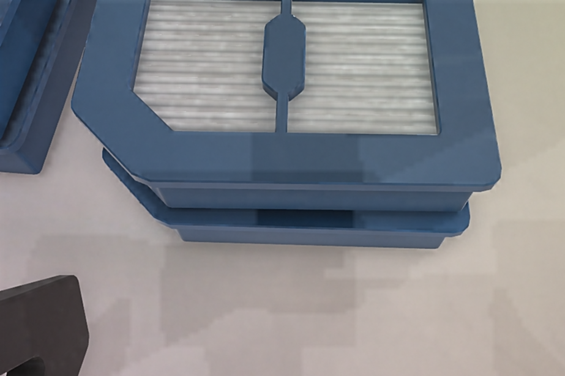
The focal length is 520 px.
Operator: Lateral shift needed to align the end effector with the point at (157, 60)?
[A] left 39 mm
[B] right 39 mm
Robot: [A]
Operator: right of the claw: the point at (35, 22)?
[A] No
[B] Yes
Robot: [A]
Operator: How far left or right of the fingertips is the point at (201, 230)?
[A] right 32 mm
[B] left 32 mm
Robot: [B]
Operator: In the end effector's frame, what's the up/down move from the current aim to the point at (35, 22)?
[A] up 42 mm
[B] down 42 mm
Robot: [A]
